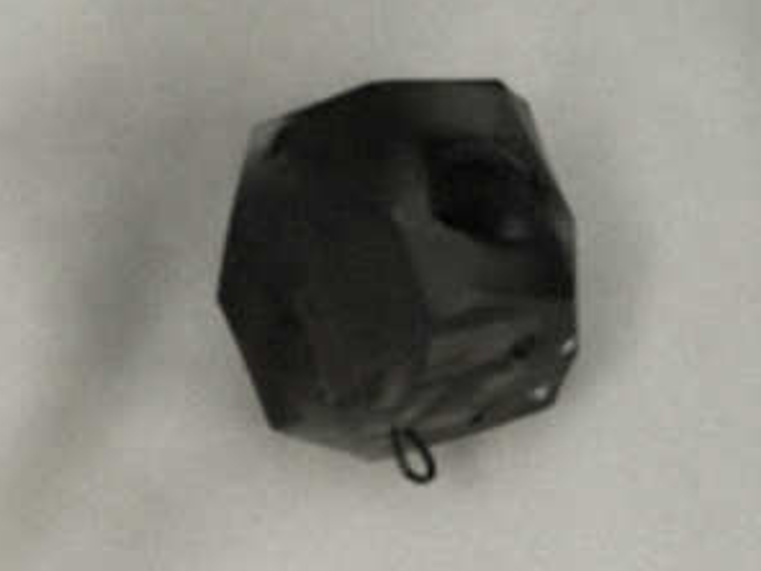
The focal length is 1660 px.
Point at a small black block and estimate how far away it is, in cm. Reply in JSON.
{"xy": [464, 312], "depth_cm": 27.8}
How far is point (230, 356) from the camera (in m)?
0.334
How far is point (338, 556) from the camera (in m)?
0.310
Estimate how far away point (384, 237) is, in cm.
28.5
